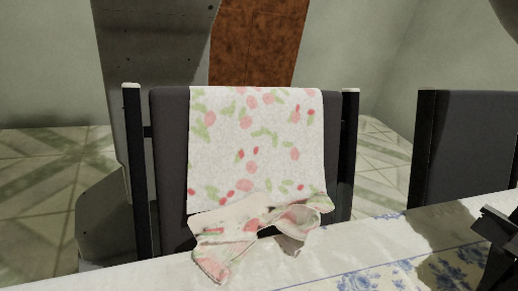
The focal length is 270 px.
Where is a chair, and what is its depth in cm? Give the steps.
Pixel: (176, 110)
Opposite edges: (129, 172), (187, 167)
Span in pixels = √((187 - 129)² + (172 - 167)²) = 58 px
Physical span ≈ 7.5 cm
Distance from the camera = focal length · physical span / span in pixels = 270 · 7.5 / 58 = 34.9 cm
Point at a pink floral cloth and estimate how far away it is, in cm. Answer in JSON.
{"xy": [232, 136], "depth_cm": 39.5}
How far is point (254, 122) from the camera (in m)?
0.401
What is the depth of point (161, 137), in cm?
36.7
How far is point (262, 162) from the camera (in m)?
0.419
